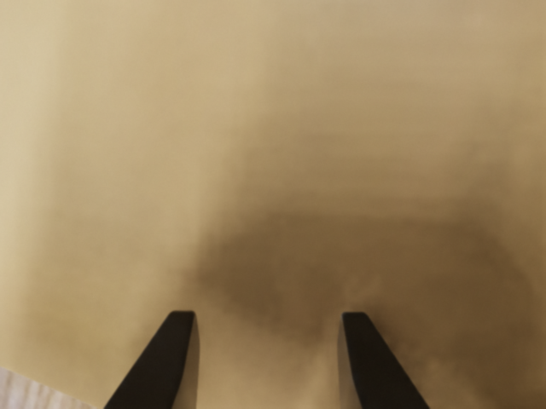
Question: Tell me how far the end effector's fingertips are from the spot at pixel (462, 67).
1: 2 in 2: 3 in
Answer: 1: 2 in

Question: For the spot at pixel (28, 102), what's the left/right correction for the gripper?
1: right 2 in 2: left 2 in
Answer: 2: left 2 in

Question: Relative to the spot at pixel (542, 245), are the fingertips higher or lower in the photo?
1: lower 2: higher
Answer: 1: lower

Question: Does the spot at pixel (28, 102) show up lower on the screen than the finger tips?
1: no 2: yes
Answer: 1: no

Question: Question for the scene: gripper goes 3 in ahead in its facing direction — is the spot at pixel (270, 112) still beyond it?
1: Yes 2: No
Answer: 2: No

